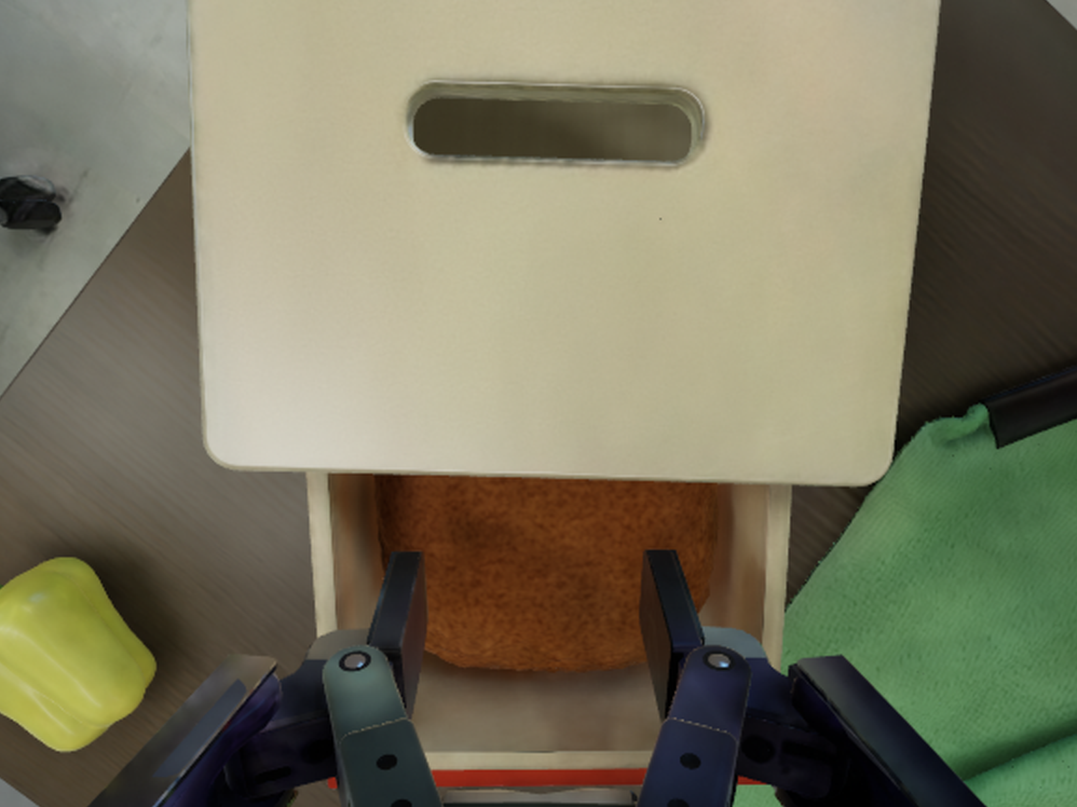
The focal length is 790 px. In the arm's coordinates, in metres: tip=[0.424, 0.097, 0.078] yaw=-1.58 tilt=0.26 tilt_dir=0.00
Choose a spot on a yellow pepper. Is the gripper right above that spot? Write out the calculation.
Yellow pepper: pixel (77, 681)
Spot straight below the gripper: (533, 560)
Error right in the picture ≈ -0.145 m
Error up in the picture ≈ -0.051 m
Picture right, in the arm's axes = (cos(yaw), sin(yaw)) = (cos(-1.58), sin(-1.58)) = (-0.009, -1.000)
Picture up, in the arm's axes = (-sin(yaw), cos(yaw)) = (1.000, -0.009)
Move = error right × picture right + error up × picture up = -0.145 × (-0.009, -1.000) + (-0.051) × (1.000, -0.009) = (-0.050, 0.145) m
New position = tip + move = (0.424, 0.097) + (-0.050, 0.145) = (0.374, 0.242) m
Length of the move = √((-0.050)² + 0.145²) = 0.153 m
Lined up (within 0.02 m)? 0.153 ≥ 0.02, so no
